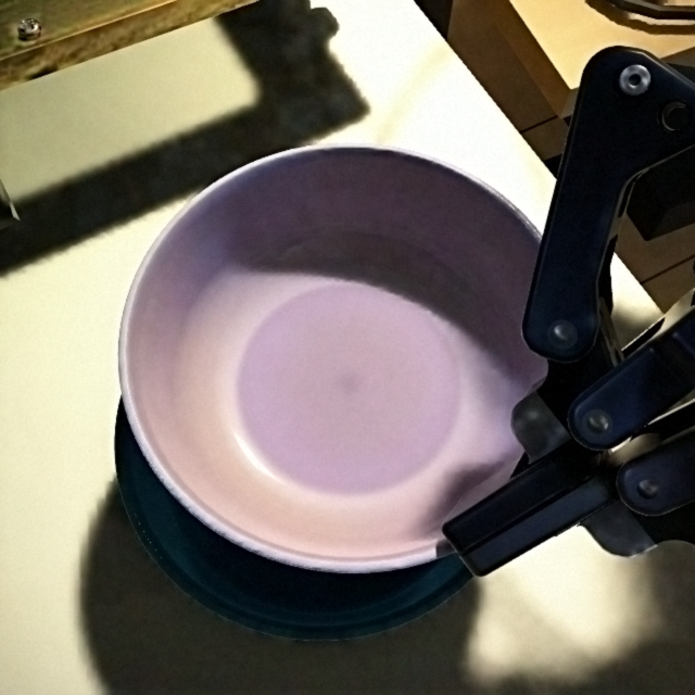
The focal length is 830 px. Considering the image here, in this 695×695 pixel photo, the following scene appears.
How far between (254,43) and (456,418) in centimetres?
19.9

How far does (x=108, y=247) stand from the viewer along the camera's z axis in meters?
0.305

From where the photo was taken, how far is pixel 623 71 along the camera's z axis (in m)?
0.146

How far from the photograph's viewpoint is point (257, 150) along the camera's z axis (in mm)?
326

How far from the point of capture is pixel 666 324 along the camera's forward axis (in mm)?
160

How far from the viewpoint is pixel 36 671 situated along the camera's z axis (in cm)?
24.3

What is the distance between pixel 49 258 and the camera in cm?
30.2

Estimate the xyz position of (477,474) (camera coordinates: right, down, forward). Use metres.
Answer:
(0.035, 0.034, 0.226)

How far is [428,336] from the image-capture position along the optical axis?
0.248m

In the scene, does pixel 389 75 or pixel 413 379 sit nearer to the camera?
pixel 413 379

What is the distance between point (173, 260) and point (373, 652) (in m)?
0.129

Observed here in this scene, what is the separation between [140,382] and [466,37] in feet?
5.095

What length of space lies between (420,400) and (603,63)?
116 millimetres

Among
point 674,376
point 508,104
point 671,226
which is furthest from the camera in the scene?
point 508,104

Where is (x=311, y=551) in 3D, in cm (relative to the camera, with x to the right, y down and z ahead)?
(-0.8, 4.8, 19.4)

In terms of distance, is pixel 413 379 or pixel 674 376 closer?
pixel 674 376

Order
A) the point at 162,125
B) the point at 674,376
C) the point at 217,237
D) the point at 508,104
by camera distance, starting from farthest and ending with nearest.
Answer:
the point at 508,104 → the point at 162,125 → the point at 217,237 → the point at 674,376

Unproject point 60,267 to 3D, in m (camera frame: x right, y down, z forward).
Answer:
(-0.104, -0.029, 0.301)

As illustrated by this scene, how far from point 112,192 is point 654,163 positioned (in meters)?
0.222

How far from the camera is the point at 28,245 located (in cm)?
30.4

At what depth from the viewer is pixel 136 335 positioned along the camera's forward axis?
0.210 metres

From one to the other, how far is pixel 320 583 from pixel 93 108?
20.8 centimetres

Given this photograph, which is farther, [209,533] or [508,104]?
[508,104]
